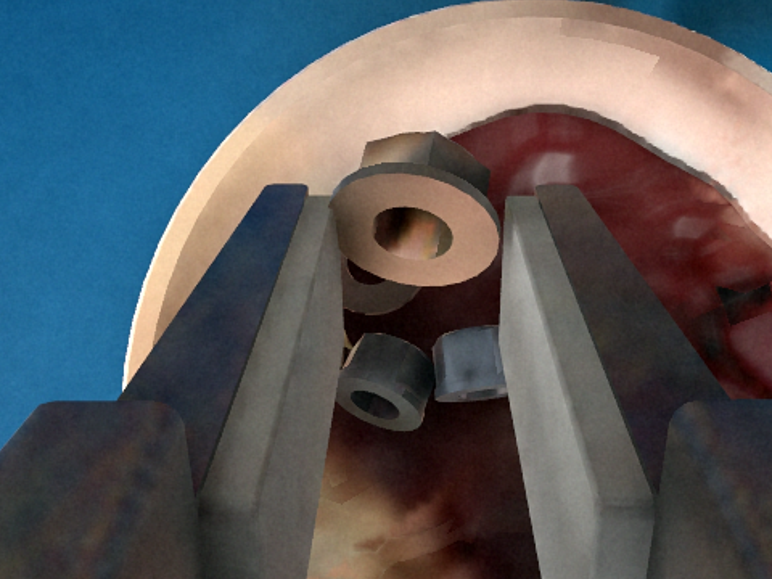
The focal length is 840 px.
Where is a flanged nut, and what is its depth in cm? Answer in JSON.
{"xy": [404, 195], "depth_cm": 7.8}
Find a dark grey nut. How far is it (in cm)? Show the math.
Pixel: (399, 394)
Opposite edges: (342, 367), (429, 395)
Span in the image = √((429 − 342)² + (395 − 367)²) = 91 px
Real span ≈ 1.4 cm
Depth = focal length × real span / span in the image = 840 × 1.4 / 91 = 12.9 cm
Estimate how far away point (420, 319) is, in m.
0.150
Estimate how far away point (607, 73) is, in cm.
12.5
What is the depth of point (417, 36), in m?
0.115
